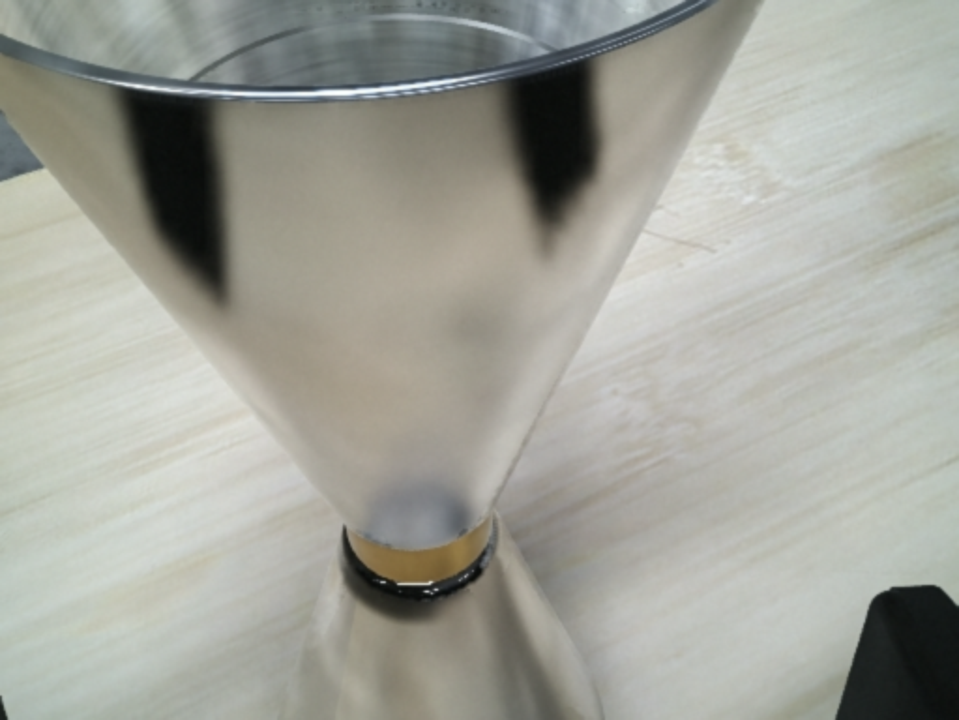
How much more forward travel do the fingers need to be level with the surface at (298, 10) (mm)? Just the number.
14
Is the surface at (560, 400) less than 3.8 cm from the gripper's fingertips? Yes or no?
no
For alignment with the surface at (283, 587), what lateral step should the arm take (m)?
0.022 to the left
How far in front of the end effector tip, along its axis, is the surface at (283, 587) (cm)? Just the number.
4.2
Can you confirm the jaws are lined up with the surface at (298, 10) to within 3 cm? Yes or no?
no
